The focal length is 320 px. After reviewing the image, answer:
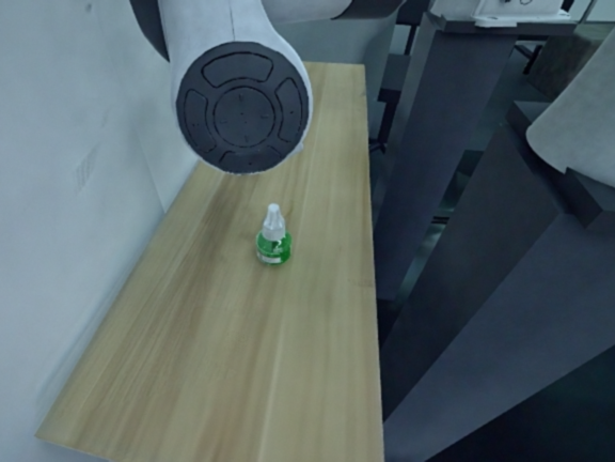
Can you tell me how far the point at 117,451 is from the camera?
0.26 m

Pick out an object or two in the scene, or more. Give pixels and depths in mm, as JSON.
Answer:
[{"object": "green liquid bottle", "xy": [279, 248], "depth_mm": 391}]

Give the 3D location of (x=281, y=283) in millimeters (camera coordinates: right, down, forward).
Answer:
(-34, 64, 391)

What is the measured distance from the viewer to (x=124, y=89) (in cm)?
33.7

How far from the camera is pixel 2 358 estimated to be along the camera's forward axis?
0.22 m

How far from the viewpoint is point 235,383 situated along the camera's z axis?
0.999 feet

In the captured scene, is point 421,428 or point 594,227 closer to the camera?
point 594,227

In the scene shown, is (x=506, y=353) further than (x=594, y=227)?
Yes

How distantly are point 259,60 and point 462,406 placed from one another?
58.3 centimetres

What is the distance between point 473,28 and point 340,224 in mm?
434

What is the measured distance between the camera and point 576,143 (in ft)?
0.89

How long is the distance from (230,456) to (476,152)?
6.872 feet

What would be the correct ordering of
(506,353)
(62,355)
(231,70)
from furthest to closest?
1. (506,353)
2. (62,355)
3. (231,70)

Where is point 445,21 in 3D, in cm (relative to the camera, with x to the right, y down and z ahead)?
(23.5, -36.4, 59.9)

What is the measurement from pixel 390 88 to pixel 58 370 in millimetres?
1417

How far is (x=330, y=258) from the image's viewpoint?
1.401 ft

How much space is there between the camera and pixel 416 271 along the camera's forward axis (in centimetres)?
132.2

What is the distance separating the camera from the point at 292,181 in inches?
21.23
